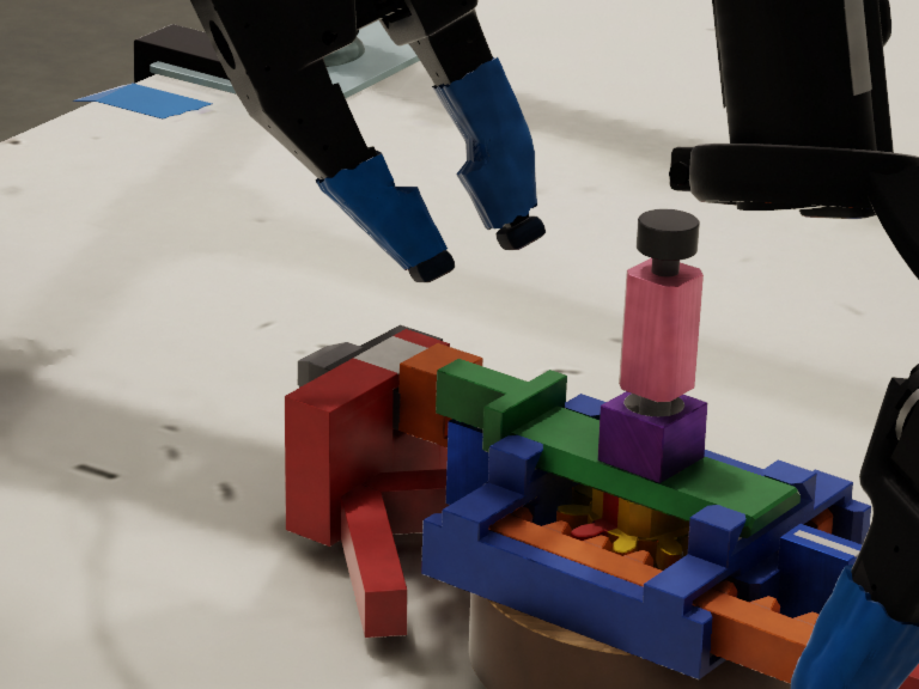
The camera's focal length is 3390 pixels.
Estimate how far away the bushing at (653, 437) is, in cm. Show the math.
Actual span ≈ 2.7 cm
Edges: (599, 434), (704, 440)
Apparent span = √((704 - 599)² + (440 - 434)²) = 105 px
Depth = focal length · actual span / apparent span = 3390 · 2.7 / 105 = 87.2 cm
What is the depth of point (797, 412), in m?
1.038
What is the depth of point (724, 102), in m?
0.737
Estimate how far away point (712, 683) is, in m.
0.851
